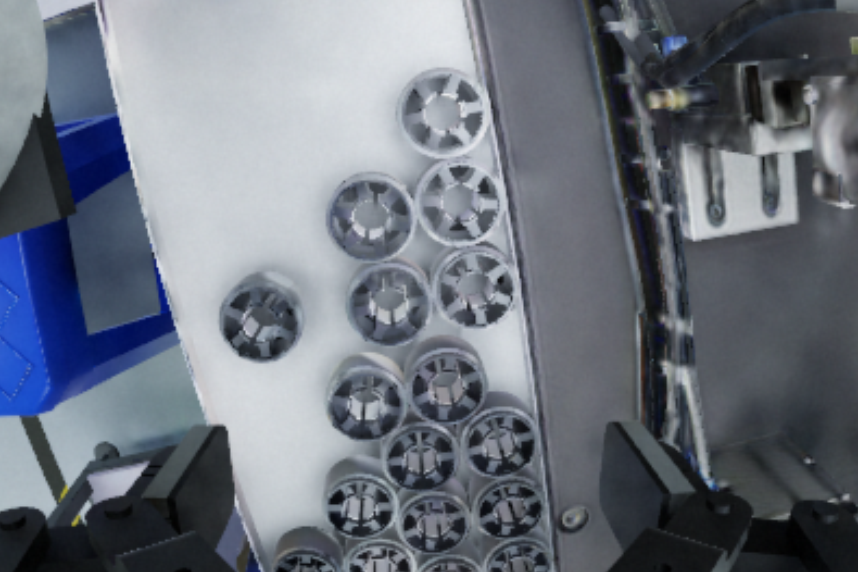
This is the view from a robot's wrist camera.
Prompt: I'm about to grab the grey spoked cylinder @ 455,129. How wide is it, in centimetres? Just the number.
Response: 3.5

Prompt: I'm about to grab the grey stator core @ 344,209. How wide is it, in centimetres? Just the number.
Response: 3.5

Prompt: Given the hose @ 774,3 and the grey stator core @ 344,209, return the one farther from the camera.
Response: grey stator core

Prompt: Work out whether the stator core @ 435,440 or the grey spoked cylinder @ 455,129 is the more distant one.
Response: stator core

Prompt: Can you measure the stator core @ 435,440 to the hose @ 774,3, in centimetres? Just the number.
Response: 21.9

